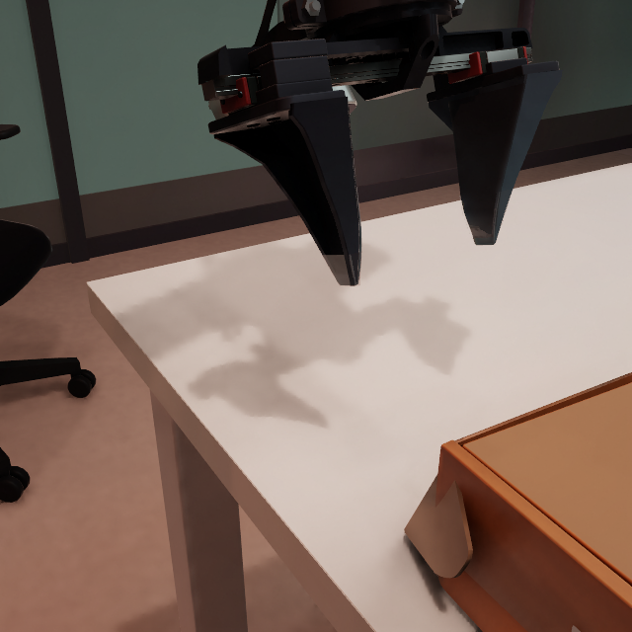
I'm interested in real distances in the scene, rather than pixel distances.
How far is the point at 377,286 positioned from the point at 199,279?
0.423ft

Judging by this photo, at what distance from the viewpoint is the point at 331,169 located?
0.907 ft

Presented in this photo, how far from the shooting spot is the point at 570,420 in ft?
0.911

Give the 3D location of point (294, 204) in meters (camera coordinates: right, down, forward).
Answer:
(-0.009, -0.045, 0.306)

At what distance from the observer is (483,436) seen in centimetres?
27.3

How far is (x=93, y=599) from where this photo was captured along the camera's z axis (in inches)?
49.13

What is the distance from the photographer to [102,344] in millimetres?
2050

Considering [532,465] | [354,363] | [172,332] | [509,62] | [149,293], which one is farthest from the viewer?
[149,293]

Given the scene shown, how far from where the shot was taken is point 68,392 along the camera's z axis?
72.03 inches

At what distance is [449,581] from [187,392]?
0.616 feet

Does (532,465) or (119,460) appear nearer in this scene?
(532,465)

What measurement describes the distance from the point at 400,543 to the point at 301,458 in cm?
7.0

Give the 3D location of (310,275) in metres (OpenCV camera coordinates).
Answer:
(-0.004, -0.030, 0.554)

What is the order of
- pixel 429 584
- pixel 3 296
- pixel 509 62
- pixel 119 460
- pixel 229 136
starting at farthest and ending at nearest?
pixel 119 460 > pixel 3 296 > pixel 509 62 > pixel 229 136 > pixel 429 584

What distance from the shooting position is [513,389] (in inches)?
16.11

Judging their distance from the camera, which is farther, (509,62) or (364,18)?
(509,62)

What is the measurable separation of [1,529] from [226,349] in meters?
1.148

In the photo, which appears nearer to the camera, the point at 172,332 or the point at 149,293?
the point at 172,332

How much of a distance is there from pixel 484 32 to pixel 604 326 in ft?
0.712

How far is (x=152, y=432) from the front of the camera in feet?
5.500

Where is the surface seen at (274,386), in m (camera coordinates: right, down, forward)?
(-0.023, 0.039, 0.415)

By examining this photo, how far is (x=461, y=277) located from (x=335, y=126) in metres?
0.295

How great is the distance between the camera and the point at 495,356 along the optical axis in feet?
1.448
